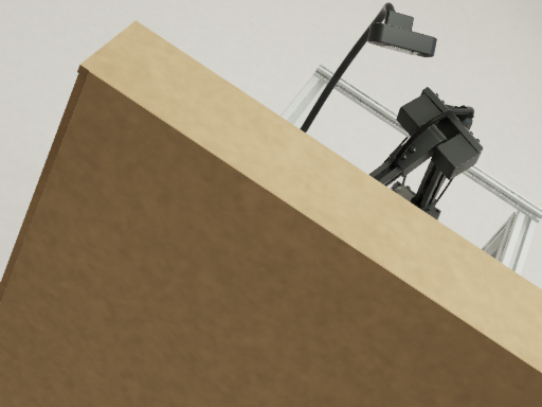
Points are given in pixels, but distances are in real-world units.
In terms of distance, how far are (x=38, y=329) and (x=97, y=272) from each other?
150 millimetres

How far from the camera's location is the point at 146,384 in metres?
1.120

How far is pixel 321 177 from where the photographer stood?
93.8cm

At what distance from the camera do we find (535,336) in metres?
0.913

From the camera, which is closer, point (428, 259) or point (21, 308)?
point (428, 259)

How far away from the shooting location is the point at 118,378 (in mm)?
1136

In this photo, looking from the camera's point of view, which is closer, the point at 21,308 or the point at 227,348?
the point at 227,348

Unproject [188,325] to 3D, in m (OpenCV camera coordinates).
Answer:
(-0.089, 0.133, 1.037)

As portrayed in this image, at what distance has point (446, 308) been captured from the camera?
88.7 centimetres

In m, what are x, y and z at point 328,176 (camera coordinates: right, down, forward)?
(0.057, -0.027, 0.944)

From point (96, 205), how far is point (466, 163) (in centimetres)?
42.9

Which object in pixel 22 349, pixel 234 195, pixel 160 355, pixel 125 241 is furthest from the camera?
pixel 22 349

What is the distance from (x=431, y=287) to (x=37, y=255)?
0.450 m

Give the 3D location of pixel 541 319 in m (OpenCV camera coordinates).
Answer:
(0.266, 0.114, 0.935)

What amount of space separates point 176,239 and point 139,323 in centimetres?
14.5

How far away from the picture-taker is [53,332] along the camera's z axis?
44.71 inches

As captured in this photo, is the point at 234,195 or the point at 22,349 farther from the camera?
the point at 22,349

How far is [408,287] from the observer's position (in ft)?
2.920

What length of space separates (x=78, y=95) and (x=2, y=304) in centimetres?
34.2

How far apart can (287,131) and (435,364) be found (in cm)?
27.3

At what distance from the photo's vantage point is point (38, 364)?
3.877 ft

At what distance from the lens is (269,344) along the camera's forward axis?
1004mm

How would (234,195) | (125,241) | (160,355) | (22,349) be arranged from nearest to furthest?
(234,195)
(125,241)
(160,355)
(22,349)
